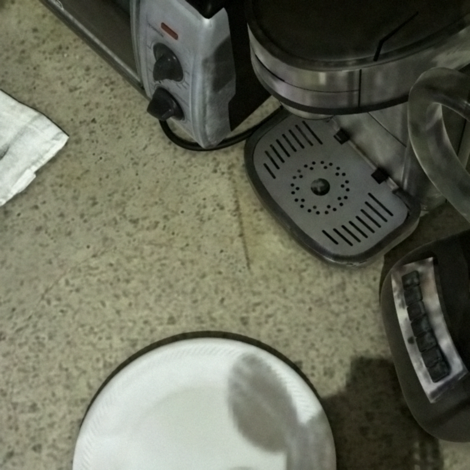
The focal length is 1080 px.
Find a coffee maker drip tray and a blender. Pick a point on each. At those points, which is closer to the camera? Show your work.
Coffee maker drip tray: pixel (346, 160), depth ≈ 100.6 cm
Blender: pixel (432, 130), depth ≈ 73.6 cm
Compare the depths: 73.6 < 100.6
Closer to the camera: blender
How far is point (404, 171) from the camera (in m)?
0.954
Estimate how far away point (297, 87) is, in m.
0.741
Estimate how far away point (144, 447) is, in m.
0.932
